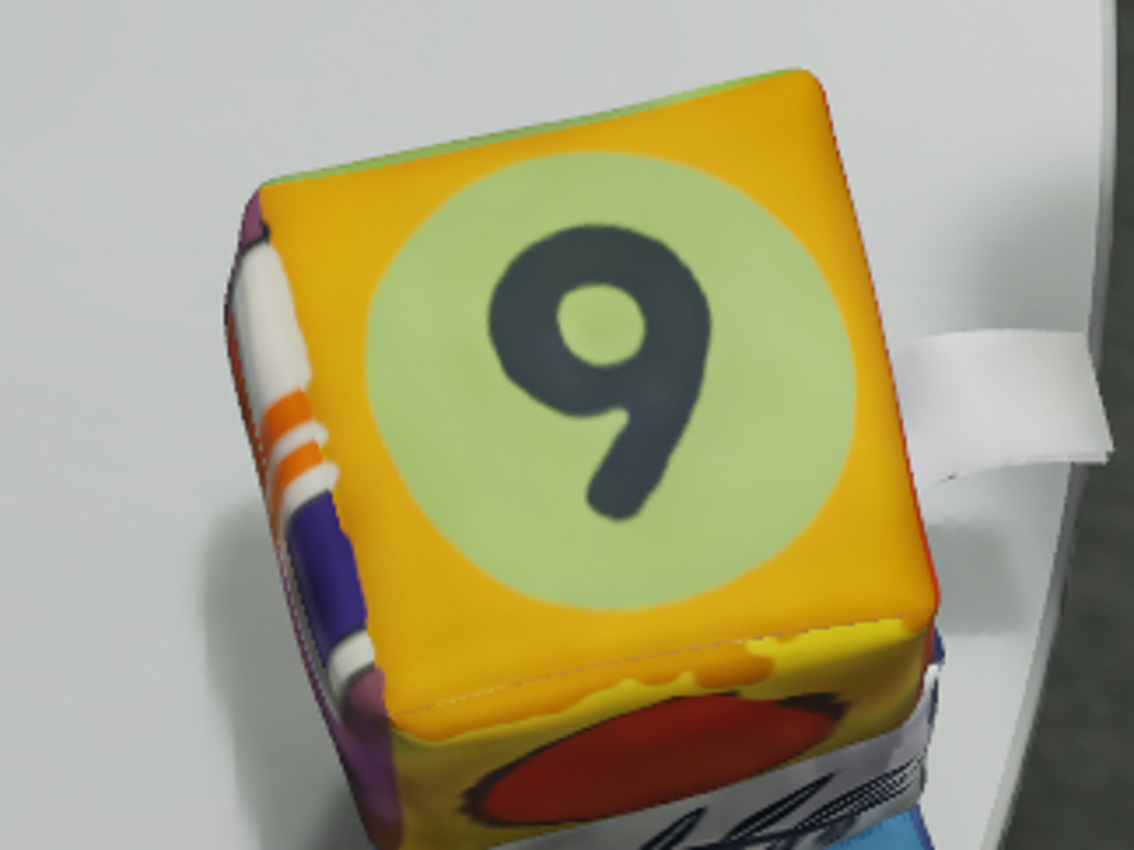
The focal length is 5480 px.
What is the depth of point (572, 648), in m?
0.702
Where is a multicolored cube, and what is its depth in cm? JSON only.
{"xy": [509, 491], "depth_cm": 70.8}
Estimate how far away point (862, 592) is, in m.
0.705
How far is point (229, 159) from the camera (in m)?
0.974
